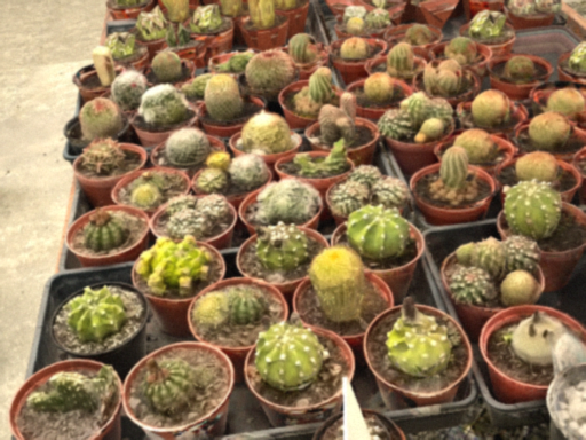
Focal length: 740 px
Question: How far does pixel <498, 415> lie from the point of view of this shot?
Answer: 67.1 centimetres

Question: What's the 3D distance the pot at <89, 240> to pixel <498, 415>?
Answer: 48.2 centimetres

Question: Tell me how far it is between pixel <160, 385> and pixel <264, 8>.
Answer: 88.2 centimetres

